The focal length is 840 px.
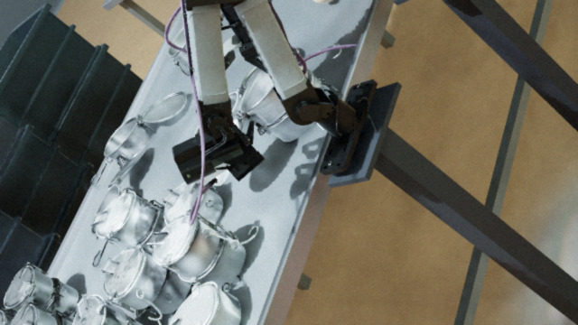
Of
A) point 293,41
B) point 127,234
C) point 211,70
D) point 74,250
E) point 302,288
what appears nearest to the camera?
point 211,70

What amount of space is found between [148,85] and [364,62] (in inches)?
43.88

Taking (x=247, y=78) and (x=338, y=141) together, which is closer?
(x=338, y=141)

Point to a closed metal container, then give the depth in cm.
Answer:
(182, 245), 163.0 cm

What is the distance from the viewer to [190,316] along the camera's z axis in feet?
5.25

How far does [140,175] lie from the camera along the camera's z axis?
2347 millimetres

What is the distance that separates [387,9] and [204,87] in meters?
0.60

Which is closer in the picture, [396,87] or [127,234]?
[396,87]

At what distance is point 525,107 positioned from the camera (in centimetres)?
223.9

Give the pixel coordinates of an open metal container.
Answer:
[139,134]

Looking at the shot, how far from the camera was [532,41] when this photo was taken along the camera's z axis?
1.90m

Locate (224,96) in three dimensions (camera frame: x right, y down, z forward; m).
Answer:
(-0.111, -0.114, 1.435)

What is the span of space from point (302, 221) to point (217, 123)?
0.29 m

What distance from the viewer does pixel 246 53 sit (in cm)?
173.0

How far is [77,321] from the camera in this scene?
71.11 inches

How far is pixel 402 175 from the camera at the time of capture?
158.9 centimetres

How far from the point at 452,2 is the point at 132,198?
2.777 feet

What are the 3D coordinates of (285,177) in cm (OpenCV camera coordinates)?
(-0.7, 3.1, 175.4)

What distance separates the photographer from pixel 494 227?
1710 mm
